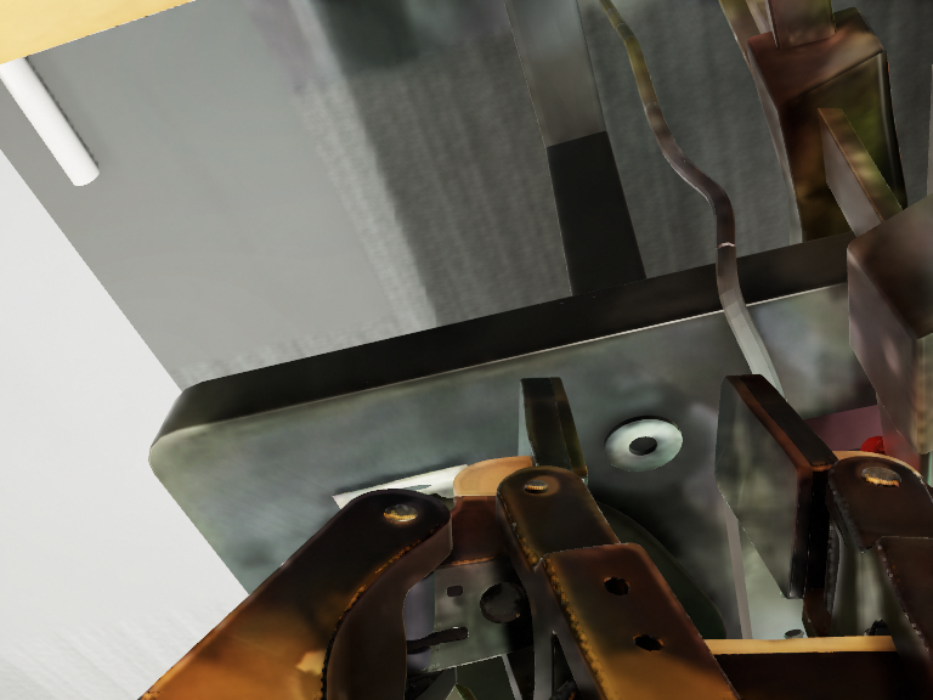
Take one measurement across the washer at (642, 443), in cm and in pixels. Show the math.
True span ≈ 2.0 cm
Endpoints: (604, 443), (681, 443)
Span in the image = 681 − 604 = 77 px
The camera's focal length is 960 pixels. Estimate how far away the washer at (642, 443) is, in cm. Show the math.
Distance from the camera = focal length × true span ÷ span in the image = 960 × 2.0 ÷ 77 = 24.9 cm
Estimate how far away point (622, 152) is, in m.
1.180
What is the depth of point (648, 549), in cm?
27.9
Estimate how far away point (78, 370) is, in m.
1.402
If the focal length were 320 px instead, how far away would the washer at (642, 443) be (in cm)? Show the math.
Distance from the camera = focal length × true span ÷ span in the image = 320 × 2.0 ÷ 77 = 8.3 cm
